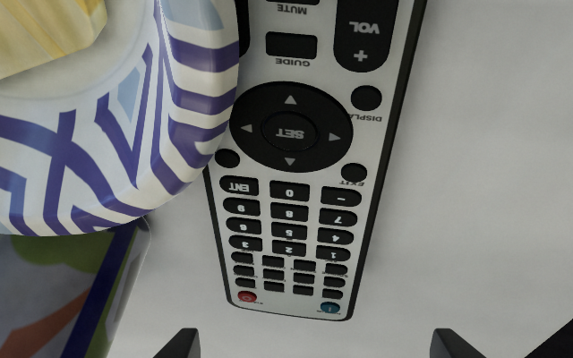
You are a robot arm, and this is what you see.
lateral and vertical gripper move to the point at x=294, y=40:
left 0 in and up 3 in
fingertips to the point at x=18, y=157:
4 in
the point at x=221, y=266 left-right relation to gripper:
left
the point at x=221, y=266 depth:
7 in
